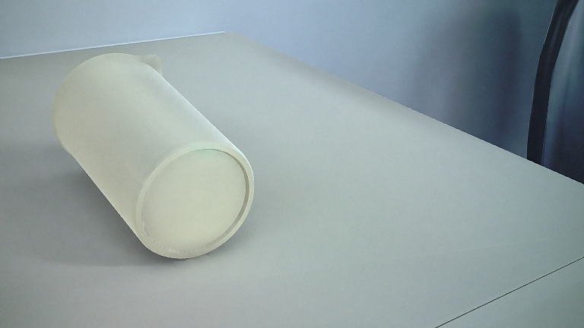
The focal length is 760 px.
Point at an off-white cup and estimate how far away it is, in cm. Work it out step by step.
Pixel: (147, 134)
Edges: (103, 193), (200, 113)
Apparent span = √((200 - 103)² + (193 - 113)²) = 126 px
Real span ≈ 5.6 cm
Depth = focal length · real span / apparent span = 760 · 5.6 / 126 = 33.8 cm
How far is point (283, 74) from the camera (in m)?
0.587
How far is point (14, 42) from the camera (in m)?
0.589
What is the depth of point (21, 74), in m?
0.543
